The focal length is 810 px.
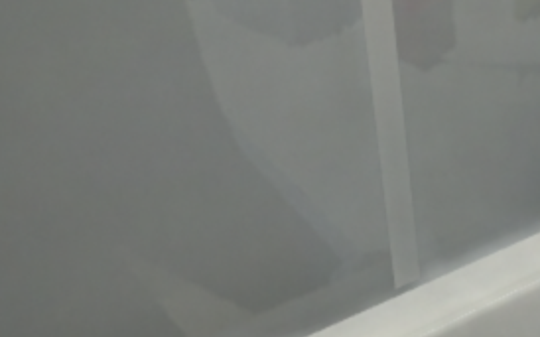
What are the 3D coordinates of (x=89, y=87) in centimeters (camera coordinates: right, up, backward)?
(-2.6, 1.2, -12.2)

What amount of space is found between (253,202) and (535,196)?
63 mm

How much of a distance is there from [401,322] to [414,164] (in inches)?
1.18

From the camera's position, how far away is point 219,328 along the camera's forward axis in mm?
148

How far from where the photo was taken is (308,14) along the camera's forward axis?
130 millimetres

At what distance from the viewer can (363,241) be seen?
0.152m

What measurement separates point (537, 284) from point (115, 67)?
91 millimetres

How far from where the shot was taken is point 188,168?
13.3 cm

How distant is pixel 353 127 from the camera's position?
142 millimetres

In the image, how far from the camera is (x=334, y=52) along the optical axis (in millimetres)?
134

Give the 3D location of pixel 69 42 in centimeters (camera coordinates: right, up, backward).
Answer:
(-2.8, 1.8, -11.9)

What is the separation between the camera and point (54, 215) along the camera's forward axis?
0.421ft

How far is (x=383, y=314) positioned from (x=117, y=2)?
0.255ft

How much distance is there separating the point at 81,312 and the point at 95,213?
1.7cm

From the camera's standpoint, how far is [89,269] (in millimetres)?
134

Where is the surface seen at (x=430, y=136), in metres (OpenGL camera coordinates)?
(0.030, 0.006, -0.149)

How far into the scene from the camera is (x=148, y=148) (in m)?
0.129
